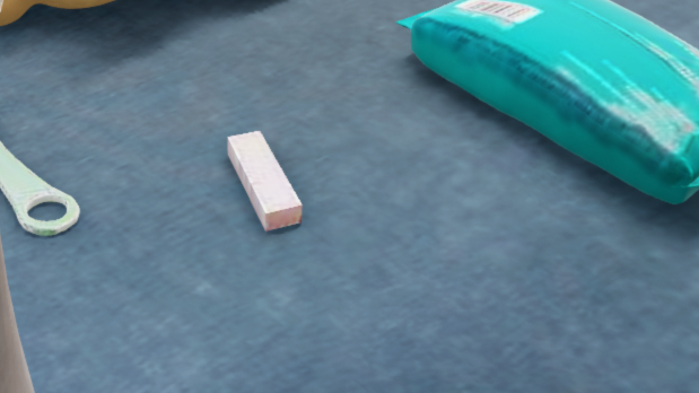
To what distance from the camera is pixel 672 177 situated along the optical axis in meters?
0.730

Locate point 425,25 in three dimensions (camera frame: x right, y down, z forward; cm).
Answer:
(4.1, -9.3, 82.5)

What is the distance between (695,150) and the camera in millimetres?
737

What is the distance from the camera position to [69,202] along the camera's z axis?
73.5cm

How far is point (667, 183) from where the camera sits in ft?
2.404

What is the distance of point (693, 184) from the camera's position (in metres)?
0.728

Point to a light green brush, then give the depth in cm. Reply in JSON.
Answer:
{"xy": [28, 192], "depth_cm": 73.9}

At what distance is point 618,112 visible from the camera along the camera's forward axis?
2.467 ft

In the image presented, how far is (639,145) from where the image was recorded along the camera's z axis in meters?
0.738

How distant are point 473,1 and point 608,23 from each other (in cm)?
7.8

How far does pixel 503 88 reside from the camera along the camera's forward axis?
0.794 metres

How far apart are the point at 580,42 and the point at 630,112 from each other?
0.059 meters

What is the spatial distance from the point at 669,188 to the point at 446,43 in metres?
0.152

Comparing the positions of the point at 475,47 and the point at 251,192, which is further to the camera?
the point at 475,47

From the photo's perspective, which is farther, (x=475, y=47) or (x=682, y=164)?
(x=475, y=47)

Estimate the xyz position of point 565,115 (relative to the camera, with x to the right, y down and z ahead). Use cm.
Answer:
(10.9, -4.1, 76.6)
